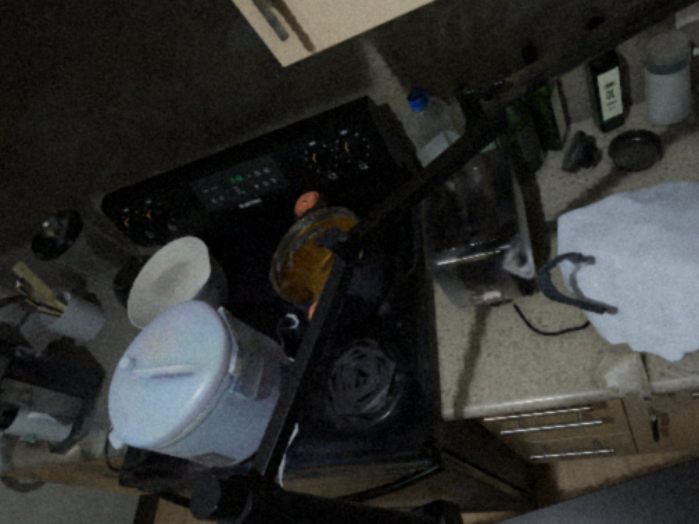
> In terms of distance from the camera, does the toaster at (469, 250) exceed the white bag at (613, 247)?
Yes.
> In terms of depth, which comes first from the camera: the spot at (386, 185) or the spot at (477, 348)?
The spot at (477, 348).
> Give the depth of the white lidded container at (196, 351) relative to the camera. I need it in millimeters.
Approx. 869 mm.
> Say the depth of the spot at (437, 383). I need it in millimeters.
Approx. 926 mm.
